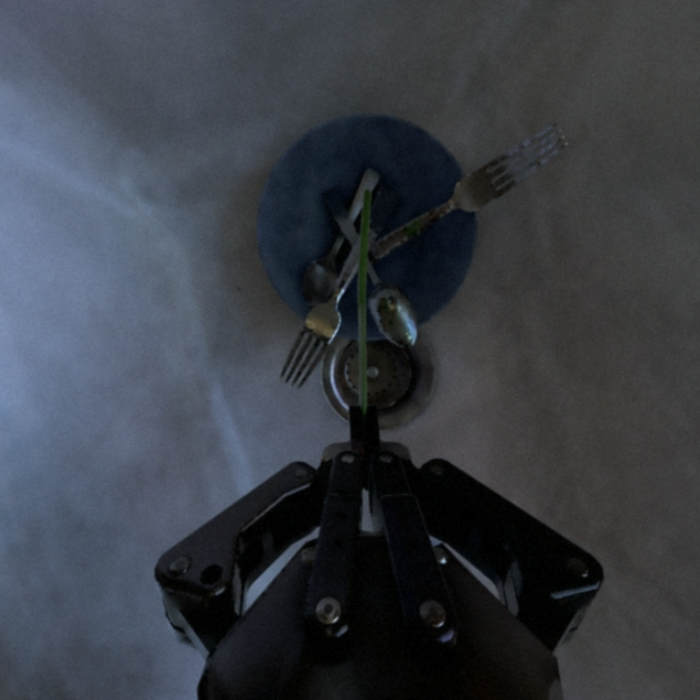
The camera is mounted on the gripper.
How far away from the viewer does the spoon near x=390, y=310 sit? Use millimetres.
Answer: ~271 millimetres.
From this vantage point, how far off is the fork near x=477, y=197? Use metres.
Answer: ~0.263 metres.
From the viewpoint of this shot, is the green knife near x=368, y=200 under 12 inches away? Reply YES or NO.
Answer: YES.
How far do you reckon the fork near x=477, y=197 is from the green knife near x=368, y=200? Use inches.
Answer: ~3.6 inches.
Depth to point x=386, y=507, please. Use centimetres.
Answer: ~11.2 centimetres.
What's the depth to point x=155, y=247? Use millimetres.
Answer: ~319 millimetres.
